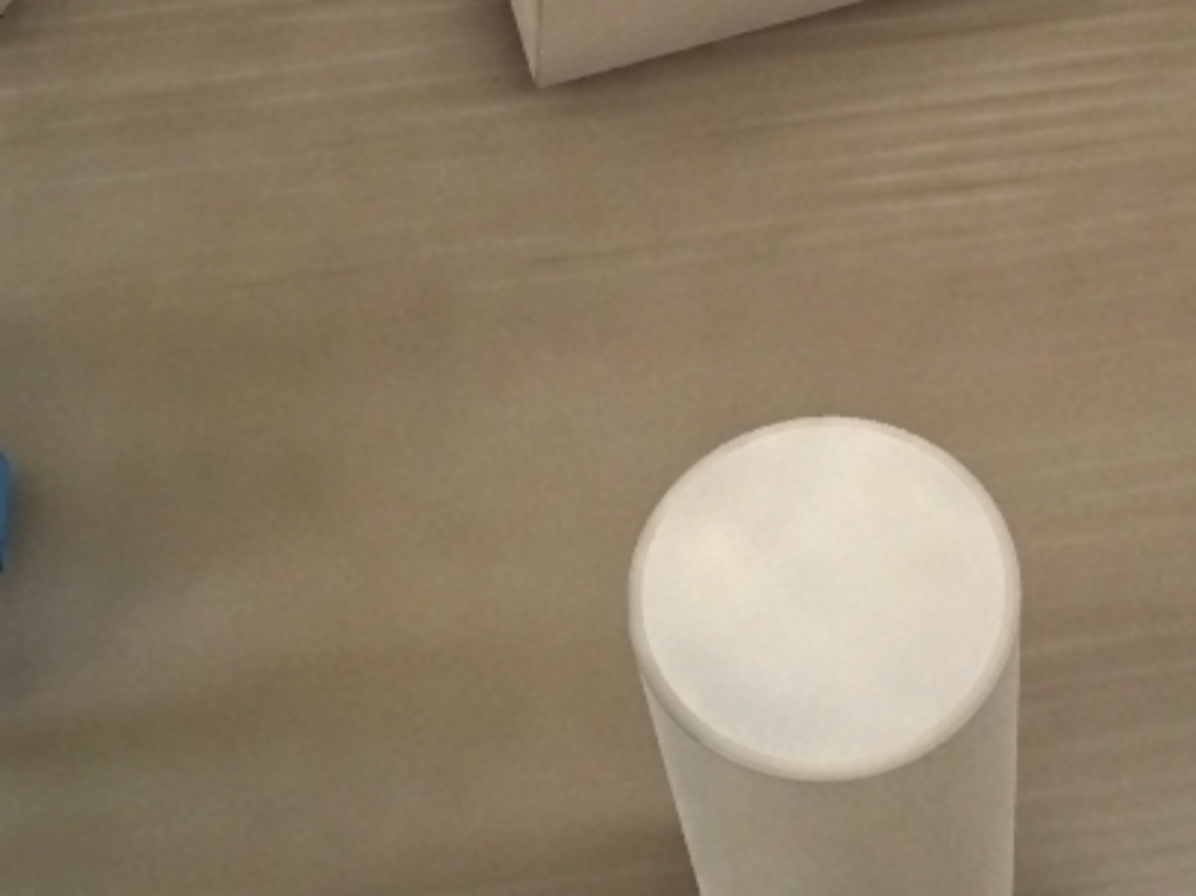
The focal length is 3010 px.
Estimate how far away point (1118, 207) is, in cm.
34.1
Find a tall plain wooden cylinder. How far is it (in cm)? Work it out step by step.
Position in the image: (897, 597)
Opposite edges: (634, 656), (1019, 656)
Apparent size = 1019 - 634 = 385 px
Physical size ≈ 2.8 cm
Distance = focal length · physical size / apparent size = 3010 · 2.8 / 385 = 21.9 cm
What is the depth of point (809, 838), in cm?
23.0
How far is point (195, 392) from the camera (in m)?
0.333
